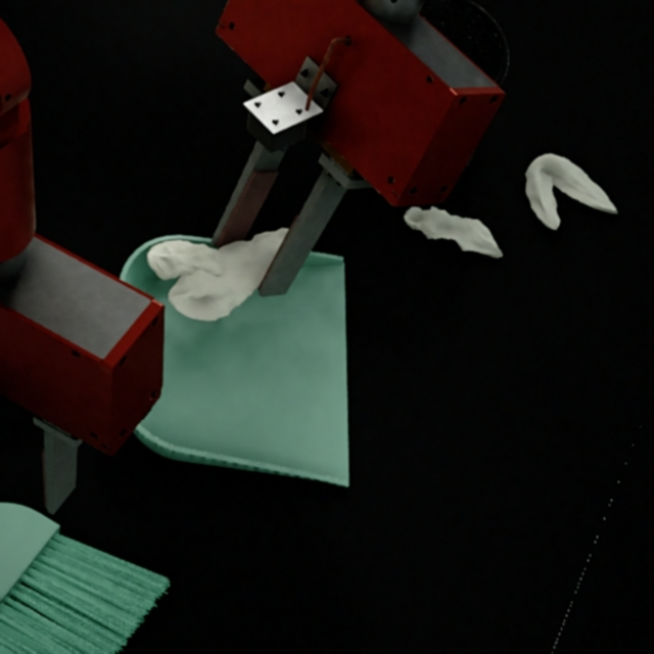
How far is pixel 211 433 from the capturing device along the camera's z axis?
134.6 cm

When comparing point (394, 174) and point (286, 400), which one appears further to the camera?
point (286, 400)

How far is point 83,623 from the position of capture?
4.153 ft

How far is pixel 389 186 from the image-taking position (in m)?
1.260

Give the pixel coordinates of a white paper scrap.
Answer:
[472,237]

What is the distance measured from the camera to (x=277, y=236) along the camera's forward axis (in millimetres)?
1377

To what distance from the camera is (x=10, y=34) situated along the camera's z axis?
0.948 m

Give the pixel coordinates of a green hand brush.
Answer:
(20, 553)

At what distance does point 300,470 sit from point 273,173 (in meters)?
0.169

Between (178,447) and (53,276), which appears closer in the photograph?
(53,276)

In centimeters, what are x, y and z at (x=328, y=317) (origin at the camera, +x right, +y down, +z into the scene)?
(0.1, -0.6, 139.8)

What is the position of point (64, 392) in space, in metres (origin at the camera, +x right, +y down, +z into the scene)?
(-0.119, 0.030, 1.083)

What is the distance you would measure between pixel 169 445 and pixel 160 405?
46mm

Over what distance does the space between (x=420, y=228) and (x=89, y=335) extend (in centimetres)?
42.0

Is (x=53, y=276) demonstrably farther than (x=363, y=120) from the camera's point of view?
No

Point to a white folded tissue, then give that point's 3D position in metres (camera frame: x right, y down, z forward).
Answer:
[545, 178], at (0.135, -0.092, 1.470)

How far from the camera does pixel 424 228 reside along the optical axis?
143.6 cm

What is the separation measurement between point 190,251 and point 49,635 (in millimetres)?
242

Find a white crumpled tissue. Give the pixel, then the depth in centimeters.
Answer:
[217, 296], 134.5 centimeters

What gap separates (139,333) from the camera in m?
1.055

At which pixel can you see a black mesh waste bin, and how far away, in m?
(501, 42), 1.411 m

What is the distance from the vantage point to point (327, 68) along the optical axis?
1.282m
